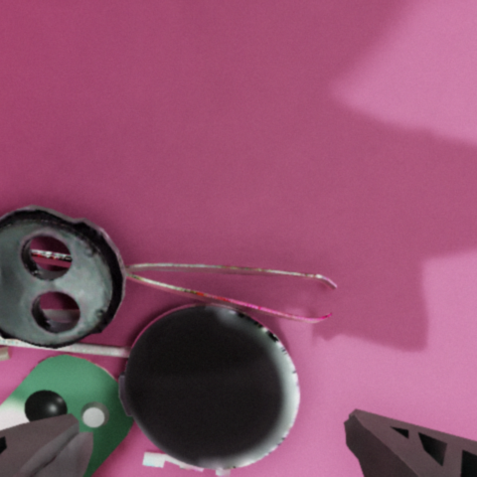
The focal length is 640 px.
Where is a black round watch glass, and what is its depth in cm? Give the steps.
Pixel: (236, 381)
Edges: (132, 346), (292, 426)
Apparent span = √((292 − 132)² + (426 − 346)²) = 179 px
Physical span ≈ 4.0 cm
Depth = focal length × physical span / apparent span = 640 × 4.0 / 179 = 14.3 cm
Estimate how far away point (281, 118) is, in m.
0.137
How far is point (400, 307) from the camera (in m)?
0.146
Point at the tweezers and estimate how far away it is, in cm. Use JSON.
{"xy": [210, 269], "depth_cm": 13.9}
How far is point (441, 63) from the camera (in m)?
0.136
